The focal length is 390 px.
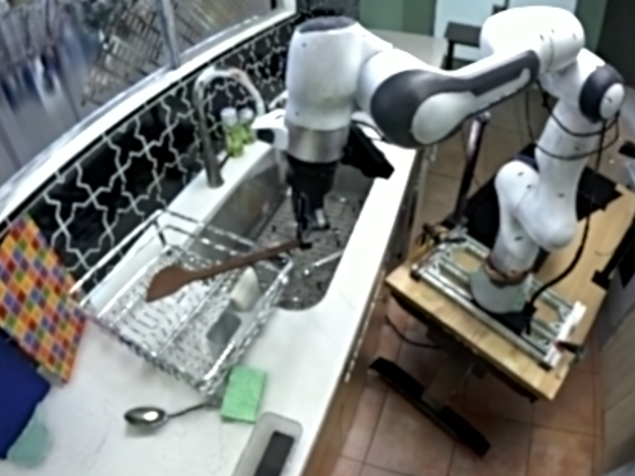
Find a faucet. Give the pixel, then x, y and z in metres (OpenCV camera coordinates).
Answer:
[244, 78], at (-0.180, -0.393, 0.897)

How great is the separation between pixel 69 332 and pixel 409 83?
83.2cm

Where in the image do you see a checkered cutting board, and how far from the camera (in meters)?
[29,271], 0.631 meters

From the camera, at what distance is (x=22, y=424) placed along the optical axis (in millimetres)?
600

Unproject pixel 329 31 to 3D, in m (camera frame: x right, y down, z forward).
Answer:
(0.014, -0.228, 0.389)

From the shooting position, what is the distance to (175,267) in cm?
63.7

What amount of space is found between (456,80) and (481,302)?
76.8 centimetres

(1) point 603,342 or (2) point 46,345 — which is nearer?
(2) point 46,345

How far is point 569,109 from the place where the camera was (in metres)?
0.606

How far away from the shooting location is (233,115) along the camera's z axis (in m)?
1.196

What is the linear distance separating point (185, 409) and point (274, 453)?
192 mm

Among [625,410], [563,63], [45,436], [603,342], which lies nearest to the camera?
[563,63]

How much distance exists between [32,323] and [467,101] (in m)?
0.830

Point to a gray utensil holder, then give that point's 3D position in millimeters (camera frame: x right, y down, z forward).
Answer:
(219, 340), at (-189, 197, 719)

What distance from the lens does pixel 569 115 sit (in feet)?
2.015

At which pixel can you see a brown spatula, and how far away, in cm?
(169,277), 62.5 cm

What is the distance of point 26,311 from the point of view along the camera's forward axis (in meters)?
0.604

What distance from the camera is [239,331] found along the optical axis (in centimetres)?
66.1

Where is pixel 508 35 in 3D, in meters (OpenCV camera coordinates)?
(0.256, -0.274, 0.434)

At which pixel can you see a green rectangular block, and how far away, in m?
(236, 398), 0.670 m

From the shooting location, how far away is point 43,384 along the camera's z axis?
2.176ft

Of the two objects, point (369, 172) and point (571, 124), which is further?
point (571, 124)
